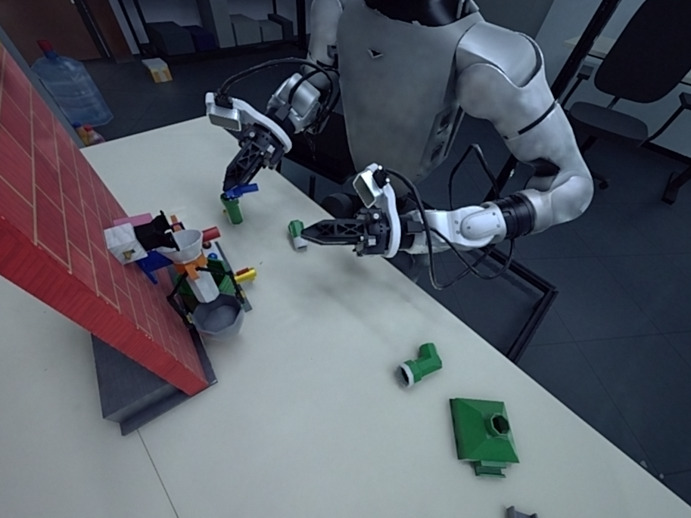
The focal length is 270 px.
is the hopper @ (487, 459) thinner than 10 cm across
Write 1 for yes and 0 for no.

1

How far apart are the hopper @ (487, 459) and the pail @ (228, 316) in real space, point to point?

34.4 cm

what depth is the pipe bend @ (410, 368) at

34.7 cm

